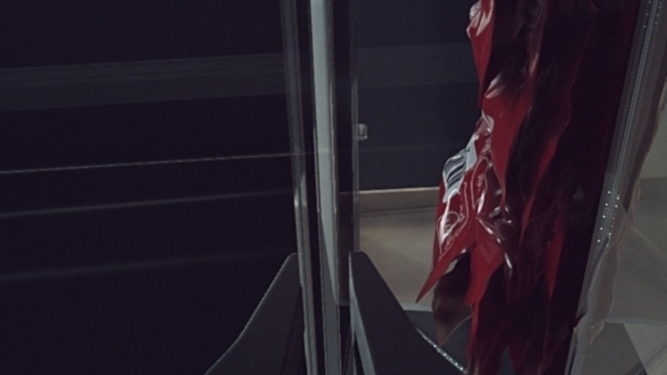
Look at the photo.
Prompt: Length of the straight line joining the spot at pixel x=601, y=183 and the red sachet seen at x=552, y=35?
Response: 4.9 cm.

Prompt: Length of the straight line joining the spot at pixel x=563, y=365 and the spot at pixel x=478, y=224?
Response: 4.4 cm.

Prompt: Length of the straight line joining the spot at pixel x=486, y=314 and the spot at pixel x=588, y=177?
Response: 4.0 cm.

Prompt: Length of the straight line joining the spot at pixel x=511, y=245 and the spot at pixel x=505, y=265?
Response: 0.6 cm.

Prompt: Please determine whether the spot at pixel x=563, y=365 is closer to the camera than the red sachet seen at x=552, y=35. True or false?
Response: False.

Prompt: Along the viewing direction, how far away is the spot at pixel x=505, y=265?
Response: 13.2 cm.

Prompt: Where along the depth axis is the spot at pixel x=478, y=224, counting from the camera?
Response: 14.7 cm.

